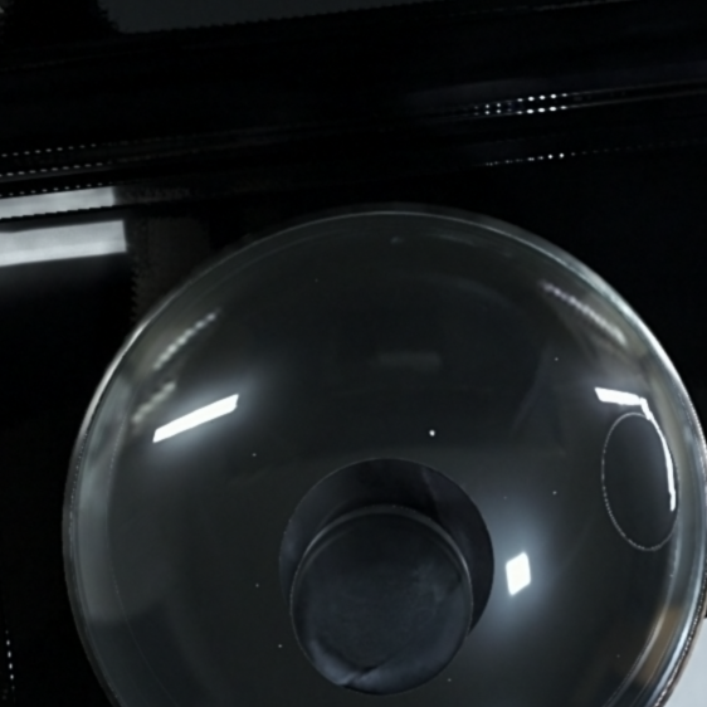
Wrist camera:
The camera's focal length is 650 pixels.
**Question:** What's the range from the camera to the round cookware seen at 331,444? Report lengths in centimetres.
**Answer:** 17.9

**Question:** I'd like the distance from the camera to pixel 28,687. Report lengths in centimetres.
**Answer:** 33.4

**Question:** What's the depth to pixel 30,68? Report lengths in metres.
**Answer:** 0.208

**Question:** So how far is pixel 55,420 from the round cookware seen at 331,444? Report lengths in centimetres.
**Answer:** 18.7

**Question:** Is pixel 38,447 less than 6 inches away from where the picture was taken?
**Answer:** No

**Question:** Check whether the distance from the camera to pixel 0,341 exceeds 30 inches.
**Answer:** No

